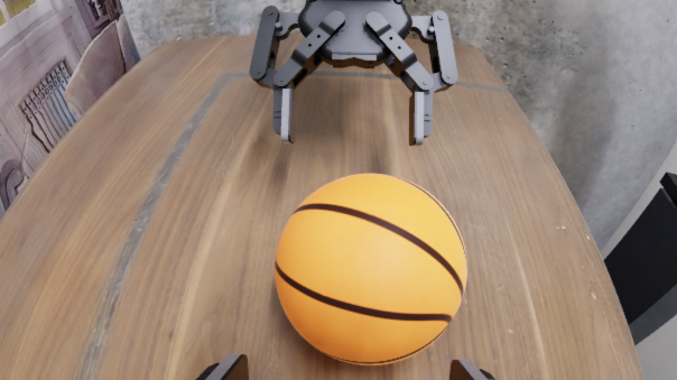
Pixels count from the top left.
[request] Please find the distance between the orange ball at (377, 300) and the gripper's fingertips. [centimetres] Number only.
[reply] 4
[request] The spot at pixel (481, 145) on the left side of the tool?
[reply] no
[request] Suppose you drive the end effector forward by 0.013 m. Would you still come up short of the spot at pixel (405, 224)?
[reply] yes
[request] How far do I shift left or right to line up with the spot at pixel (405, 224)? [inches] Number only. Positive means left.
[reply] -1
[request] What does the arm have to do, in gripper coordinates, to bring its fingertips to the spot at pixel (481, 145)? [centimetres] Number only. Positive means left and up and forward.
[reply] [-17, 17, 27]
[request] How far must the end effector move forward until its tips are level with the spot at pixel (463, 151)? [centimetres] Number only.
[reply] 26
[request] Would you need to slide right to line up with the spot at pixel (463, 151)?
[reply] yes
